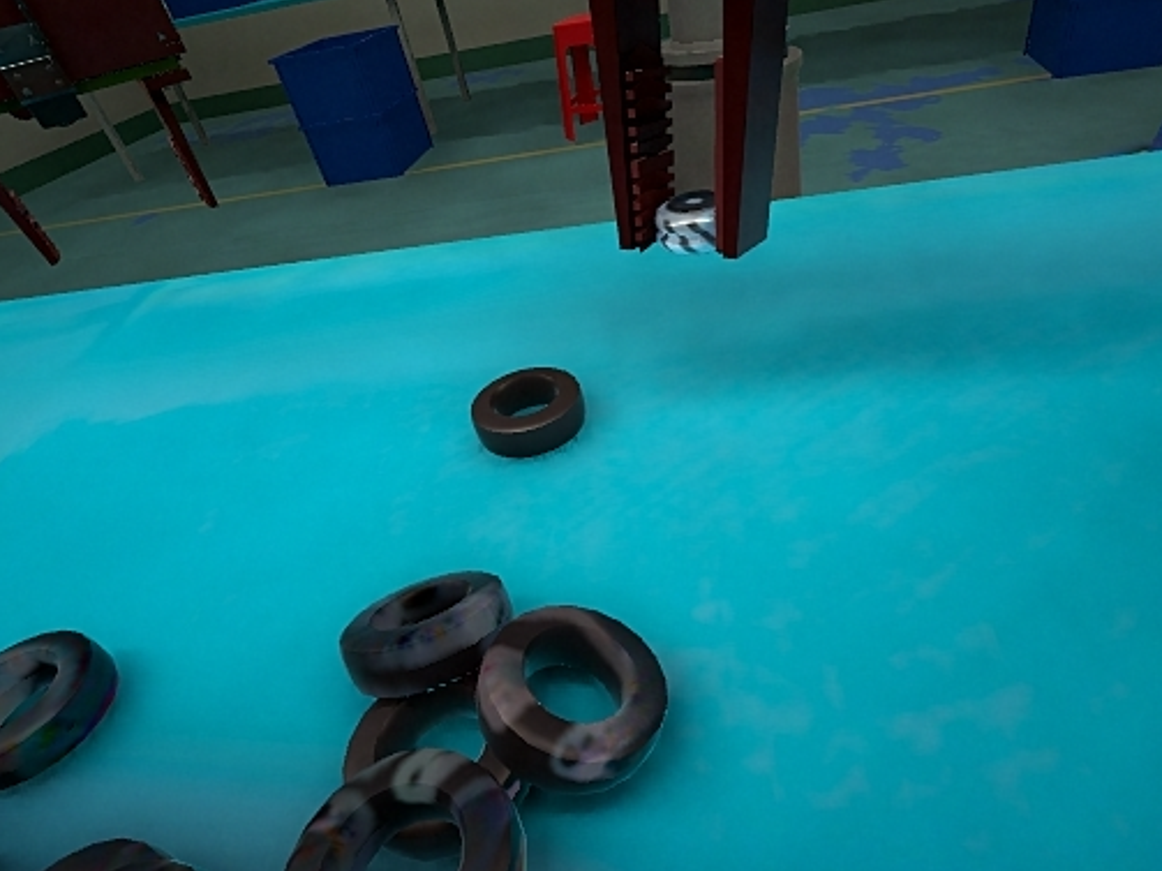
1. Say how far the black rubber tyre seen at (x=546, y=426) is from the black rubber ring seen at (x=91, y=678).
A string stretched from the black rubber tyre seen at (x=546, y=426) to the black rubber ring seen at (x=91, y=678) would measure 124 mm.
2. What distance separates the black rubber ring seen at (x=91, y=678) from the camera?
In this image, the depth of the black rubber ring seen at (x=91, y=678) is roughly 155 mm.
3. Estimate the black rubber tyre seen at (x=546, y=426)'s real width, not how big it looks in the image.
Edge to edge, the black rubber tyre seen at (x=546, y=426) spans 35 mm.
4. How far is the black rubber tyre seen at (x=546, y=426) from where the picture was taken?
The black rubber tyre seen at (x=546, y=426) is at a depth of 200 mm.
